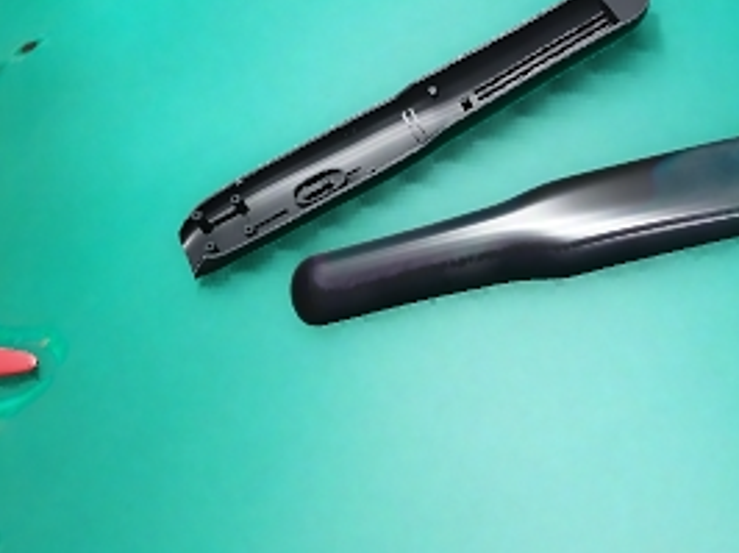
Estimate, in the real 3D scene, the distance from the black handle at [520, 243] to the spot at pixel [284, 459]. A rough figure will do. 13 cm.
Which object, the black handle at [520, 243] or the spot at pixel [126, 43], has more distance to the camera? The spot at pixel [126, 43].
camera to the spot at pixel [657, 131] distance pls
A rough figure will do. 59 cm.
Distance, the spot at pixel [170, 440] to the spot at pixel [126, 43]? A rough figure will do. 24 cm.
